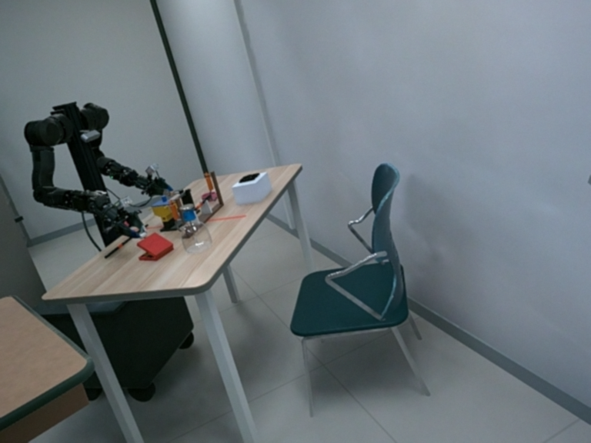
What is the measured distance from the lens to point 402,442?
1.662 meters

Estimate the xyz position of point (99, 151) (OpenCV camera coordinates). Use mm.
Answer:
(-866, -311, 2241)

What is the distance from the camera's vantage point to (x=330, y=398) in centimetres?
193.3

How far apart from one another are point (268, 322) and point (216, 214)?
77.4 centimetres

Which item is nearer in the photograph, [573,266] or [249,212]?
[573,266]

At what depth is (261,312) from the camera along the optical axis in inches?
104.84

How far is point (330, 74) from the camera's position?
2278mm

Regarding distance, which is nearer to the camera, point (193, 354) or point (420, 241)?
point (420, 241)

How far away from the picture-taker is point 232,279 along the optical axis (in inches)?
109.72

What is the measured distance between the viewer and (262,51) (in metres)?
2.915

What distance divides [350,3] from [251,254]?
1.885 meters

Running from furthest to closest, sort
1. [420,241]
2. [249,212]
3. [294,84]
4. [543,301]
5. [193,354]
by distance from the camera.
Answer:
[294,84]
[193,354]
[420,241]
[249,212]
[543,301]

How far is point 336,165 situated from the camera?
2.554 metres

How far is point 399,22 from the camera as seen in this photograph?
1717mm

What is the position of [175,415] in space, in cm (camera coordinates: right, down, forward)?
(-48.4, 78.6, 205.0)

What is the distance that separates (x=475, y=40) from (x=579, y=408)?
1.164 metres

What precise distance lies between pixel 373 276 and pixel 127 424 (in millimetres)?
1066
